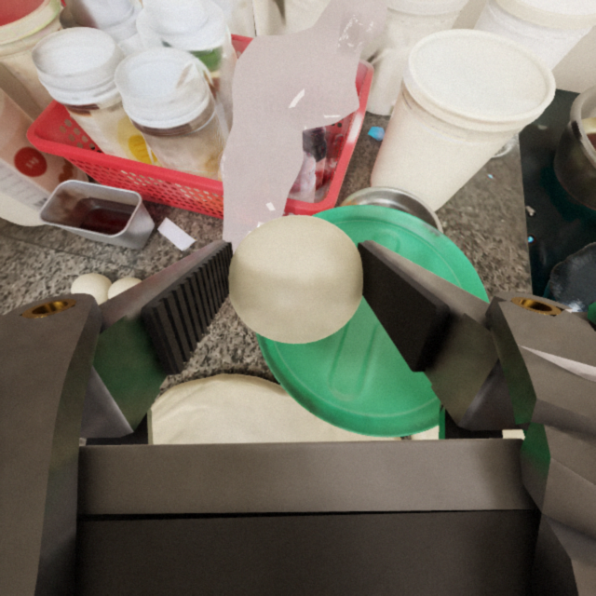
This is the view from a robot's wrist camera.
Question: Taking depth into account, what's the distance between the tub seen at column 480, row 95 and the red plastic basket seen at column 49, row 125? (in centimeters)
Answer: 60.5 cm.

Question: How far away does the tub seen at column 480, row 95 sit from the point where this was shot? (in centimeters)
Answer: 25.0 cm.

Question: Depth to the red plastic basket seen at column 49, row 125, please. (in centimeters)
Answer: 31.9 cm.

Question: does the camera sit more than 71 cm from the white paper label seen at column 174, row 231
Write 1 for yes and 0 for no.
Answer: 0

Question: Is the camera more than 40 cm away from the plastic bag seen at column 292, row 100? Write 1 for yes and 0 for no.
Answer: 0

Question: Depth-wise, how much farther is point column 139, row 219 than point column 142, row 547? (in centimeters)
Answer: 32.8 cm.

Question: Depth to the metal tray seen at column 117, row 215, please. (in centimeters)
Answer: 37.8 cm.

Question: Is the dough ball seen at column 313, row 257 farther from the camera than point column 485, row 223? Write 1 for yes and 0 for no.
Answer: 0

